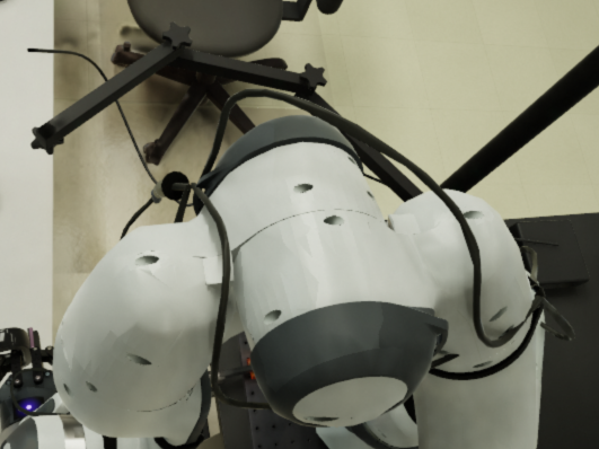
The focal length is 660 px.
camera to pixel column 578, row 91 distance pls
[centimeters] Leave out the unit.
74.5
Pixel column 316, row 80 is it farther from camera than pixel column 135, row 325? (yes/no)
Yes
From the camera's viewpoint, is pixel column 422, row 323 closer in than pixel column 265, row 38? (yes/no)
Yes
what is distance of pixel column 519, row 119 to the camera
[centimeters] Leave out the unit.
82.4
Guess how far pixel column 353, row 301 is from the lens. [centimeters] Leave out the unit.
36.8
